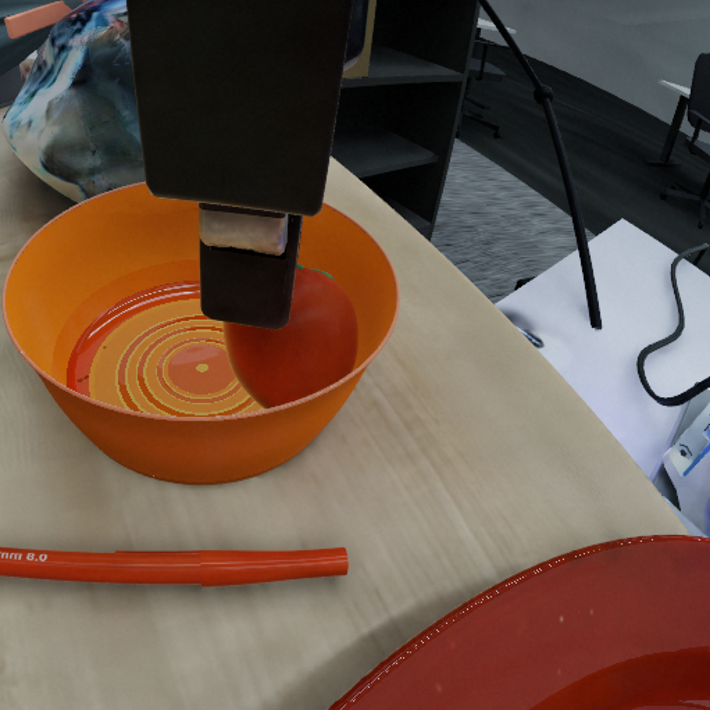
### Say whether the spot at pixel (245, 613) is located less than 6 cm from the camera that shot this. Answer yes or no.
no

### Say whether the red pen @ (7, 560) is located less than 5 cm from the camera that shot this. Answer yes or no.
no

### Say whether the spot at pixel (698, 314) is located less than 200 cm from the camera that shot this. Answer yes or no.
yes

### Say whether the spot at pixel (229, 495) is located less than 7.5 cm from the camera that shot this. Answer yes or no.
no

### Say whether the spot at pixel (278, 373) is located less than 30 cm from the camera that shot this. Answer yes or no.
yes

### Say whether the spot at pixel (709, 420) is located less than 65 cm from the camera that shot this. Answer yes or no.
yes

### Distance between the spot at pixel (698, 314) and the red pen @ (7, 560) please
80.3 cm

